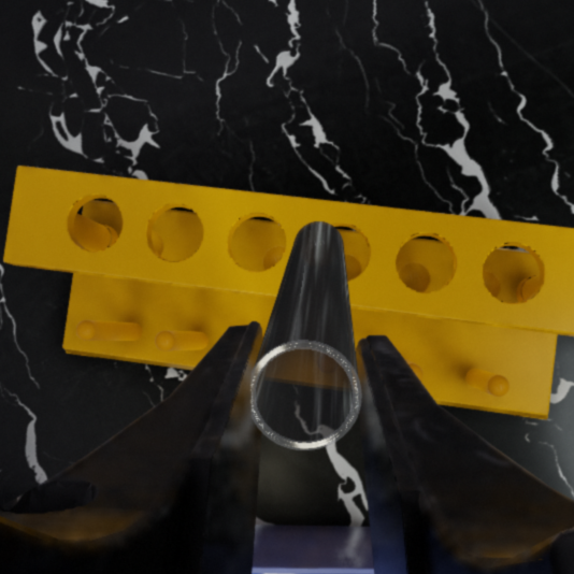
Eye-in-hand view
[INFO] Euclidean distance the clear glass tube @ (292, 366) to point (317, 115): 25.0 cm
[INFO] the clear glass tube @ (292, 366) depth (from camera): 17.0 cm
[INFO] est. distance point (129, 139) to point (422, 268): 16.1 cm
